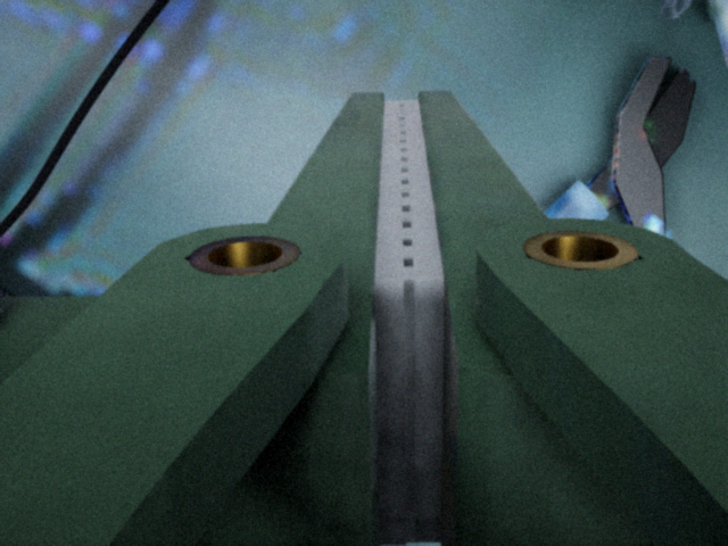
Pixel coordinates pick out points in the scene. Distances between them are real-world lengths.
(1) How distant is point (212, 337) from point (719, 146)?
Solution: 0.225 meters
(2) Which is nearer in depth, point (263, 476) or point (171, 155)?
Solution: point (263, 476)
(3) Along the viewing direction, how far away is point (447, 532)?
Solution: 0.056 meters
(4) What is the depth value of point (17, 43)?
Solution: 0.221 meters
